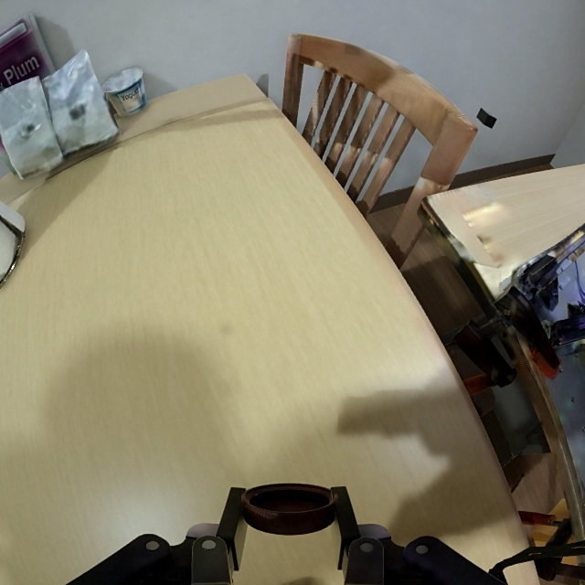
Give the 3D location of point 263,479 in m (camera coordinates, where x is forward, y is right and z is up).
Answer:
(0.214, -0.024, -0.154)

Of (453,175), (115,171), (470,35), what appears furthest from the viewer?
(470,35)

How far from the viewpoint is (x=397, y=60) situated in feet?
2.24

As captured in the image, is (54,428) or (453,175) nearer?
(54,428)

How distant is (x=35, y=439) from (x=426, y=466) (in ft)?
1.31

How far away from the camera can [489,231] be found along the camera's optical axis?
0.33 meters

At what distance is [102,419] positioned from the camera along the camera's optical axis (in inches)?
9.16

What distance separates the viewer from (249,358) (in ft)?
0.86

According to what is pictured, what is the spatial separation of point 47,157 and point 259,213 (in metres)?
0.48

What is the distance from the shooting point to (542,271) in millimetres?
261

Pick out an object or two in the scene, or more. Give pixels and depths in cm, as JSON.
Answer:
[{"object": "dark red bottle cap", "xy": [266, 512], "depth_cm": 9.1}]

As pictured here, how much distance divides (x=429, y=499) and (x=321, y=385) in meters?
0.15

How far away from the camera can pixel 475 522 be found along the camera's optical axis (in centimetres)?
18.1

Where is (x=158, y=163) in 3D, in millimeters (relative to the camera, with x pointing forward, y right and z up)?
(401, -206, 199)

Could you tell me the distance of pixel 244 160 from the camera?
1.287 feet

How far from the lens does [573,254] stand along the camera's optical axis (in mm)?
262

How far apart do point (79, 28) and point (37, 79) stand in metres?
0.15

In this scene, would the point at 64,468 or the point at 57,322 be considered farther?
the point at 57,322
